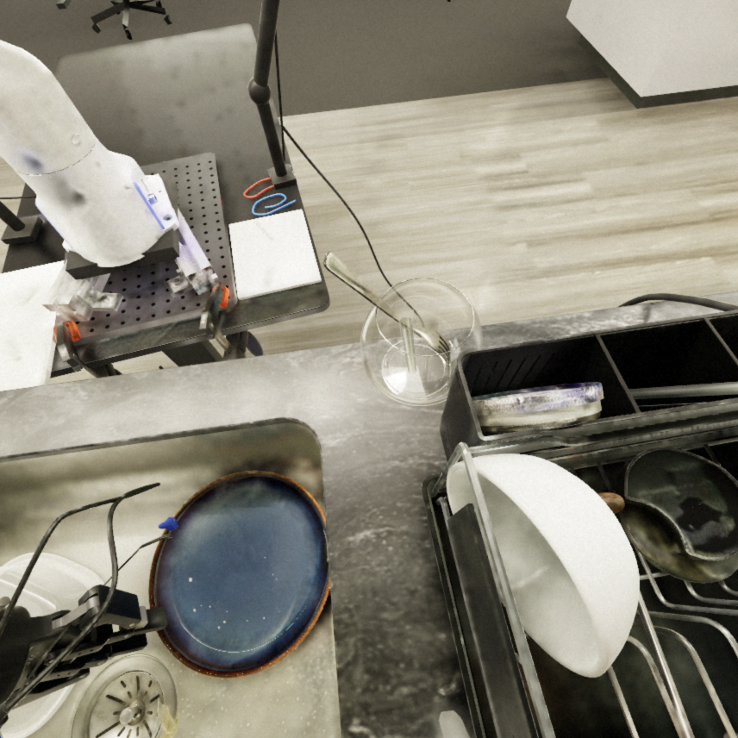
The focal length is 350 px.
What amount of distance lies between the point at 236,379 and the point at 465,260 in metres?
1.495

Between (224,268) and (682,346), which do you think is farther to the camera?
(224,268)

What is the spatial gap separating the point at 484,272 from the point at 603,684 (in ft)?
5.183

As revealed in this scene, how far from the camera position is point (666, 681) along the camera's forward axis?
0.554 ft

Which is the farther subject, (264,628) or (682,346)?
(264,628)

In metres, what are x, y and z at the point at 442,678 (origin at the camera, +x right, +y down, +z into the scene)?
(0.058, 0.246, 0.260)

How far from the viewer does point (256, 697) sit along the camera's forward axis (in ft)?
1.203

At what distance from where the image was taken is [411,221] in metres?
1.829

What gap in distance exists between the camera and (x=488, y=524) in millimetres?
165

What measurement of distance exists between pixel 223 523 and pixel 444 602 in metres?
0.300

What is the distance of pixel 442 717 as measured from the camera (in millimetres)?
248

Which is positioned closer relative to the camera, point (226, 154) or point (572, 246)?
point (226, 154)

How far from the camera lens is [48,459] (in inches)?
15.98

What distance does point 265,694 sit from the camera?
0.367 m

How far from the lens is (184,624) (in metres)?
0.392

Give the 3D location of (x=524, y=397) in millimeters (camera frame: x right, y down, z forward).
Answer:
(88, 17, 198)

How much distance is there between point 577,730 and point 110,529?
393 millimetres
